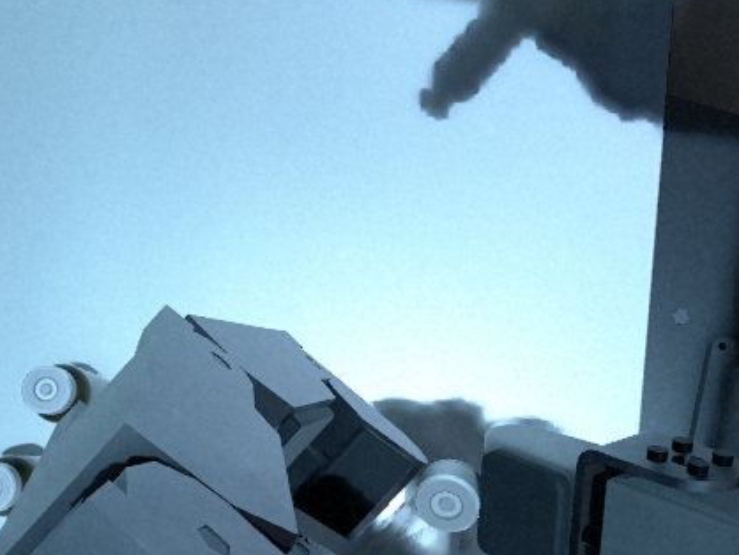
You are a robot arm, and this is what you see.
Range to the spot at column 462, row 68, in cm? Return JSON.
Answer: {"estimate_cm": 37.2}
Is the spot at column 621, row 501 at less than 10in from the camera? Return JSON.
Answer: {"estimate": true}
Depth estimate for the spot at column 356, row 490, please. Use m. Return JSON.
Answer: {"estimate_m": 0.195}
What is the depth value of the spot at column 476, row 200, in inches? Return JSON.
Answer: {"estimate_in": 14.3}
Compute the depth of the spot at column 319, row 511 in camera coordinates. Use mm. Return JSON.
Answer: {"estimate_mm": 194}
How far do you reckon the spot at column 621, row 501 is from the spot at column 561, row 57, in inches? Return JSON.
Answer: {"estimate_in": 9.4}
